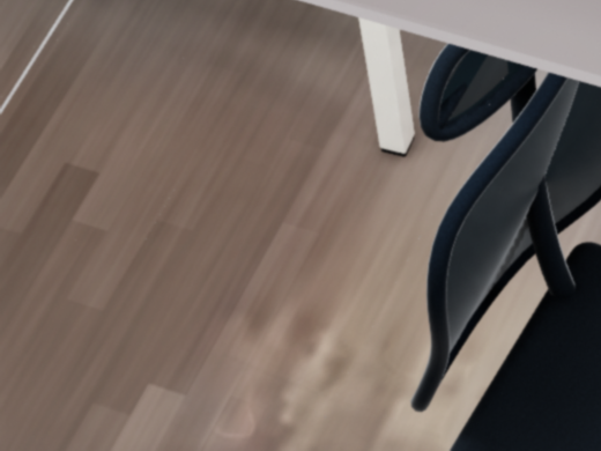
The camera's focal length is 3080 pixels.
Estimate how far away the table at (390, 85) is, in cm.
547.6
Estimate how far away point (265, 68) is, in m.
5.54
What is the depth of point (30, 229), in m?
5.36
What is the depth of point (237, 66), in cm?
554.9
